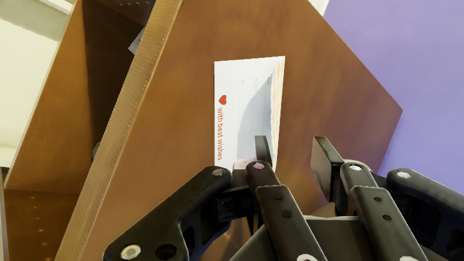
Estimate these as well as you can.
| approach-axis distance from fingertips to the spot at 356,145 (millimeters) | 171 |
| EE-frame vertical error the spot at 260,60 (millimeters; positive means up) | +49 |
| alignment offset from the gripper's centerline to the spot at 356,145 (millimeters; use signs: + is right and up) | [+117, -73] |
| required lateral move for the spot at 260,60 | left |
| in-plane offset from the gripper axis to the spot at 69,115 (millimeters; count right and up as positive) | [-323, -73] |
